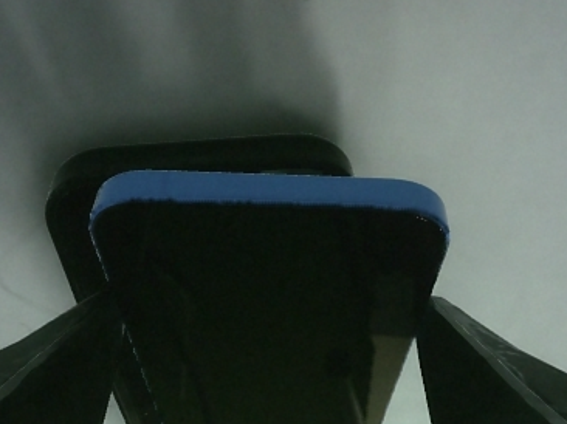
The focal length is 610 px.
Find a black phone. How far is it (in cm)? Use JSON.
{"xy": [304, 291], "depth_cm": 13.3}
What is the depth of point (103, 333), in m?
0.13
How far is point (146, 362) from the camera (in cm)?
16.3
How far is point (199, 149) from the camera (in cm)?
14.2
